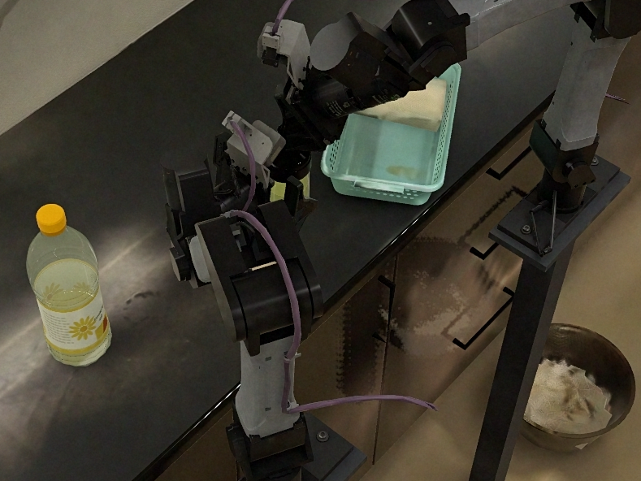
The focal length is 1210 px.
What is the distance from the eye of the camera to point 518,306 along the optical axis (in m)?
1.948

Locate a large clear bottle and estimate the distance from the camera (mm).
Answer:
(58, 279), 1431 mm

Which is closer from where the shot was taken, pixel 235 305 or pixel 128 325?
pixel 235 305

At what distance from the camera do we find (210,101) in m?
1.901

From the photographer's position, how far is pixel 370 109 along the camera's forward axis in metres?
1.868

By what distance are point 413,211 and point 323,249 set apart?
0.488ft

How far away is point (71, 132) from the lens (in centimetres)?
185.1

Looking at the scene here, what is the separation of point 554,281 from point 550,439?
2.106 feet

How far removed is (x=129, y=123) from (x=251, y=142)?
0.464 meters

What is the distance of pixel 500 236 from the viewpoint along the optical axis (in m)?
1.730

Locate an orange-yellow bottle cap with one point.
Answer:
(49, 223)

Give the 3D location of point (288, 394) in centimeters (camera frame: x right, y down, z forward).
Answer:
(-3.4, 16.2, 127.6)

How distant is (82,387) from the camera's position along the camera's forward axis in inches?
61.49

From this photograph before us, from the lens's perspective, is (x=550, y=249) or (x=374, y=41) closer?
(x=374, y=41)

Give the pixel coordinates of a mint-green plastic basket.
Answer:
(389, 155)

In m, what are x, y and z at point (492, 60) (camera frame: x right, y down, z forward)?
(0.278, -0.290, 1.972)

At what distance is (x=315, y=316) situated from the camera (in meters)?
1.184

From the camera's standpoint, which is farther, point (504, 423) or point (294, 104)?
point (504, 423)

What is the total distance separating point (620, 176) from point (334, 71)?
633 millimetres

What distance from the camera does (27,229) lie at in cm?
172.8
